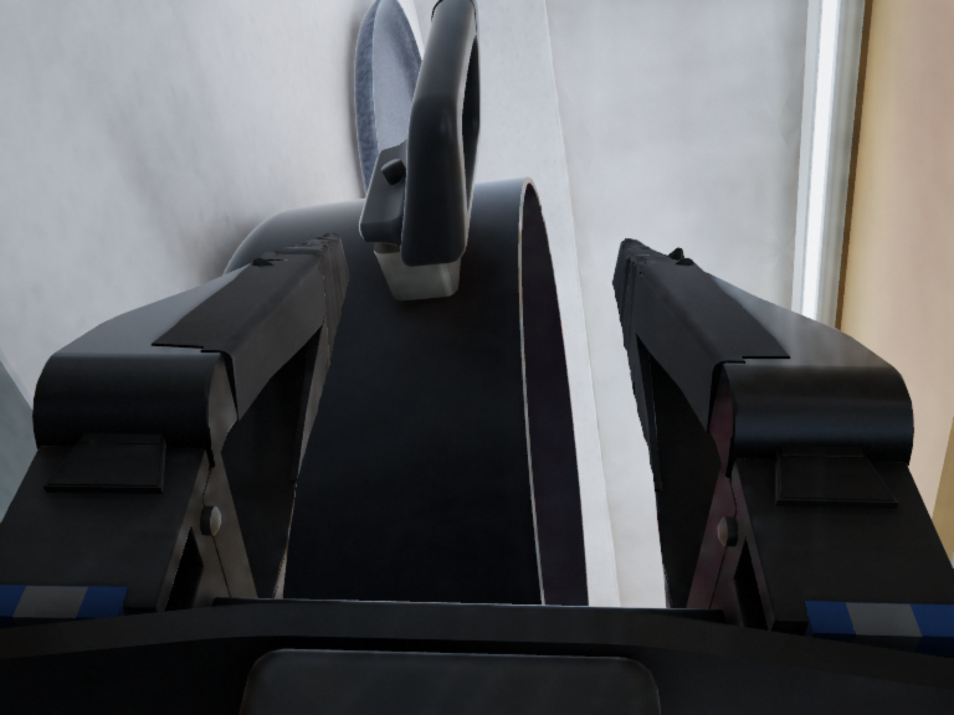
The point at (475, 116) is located 4.5 in from the end effector's fingertips.
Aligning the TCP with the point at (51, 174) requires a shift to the left.
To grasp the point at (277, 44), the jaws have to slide left.
